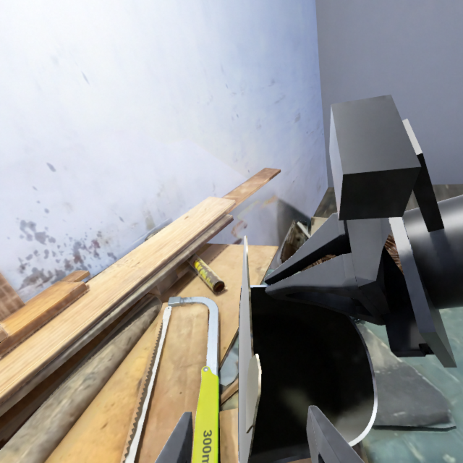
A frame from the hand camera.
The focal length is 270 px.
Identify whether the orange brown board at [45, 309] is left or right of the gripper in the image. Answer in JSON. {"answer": "left"}
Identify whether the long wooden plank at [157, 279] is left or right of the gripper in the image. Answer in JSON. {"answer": "left"}
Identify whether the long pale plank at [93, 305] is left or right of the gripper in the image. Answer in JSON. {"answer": "left"}
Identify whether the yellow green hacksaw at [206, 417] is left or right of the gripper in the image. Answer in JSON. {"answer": "left"}
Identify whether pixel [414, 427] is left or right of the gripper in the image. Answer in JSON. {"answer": "right"}
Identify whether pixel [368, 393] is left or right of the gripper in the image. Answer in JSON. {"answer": "right"}
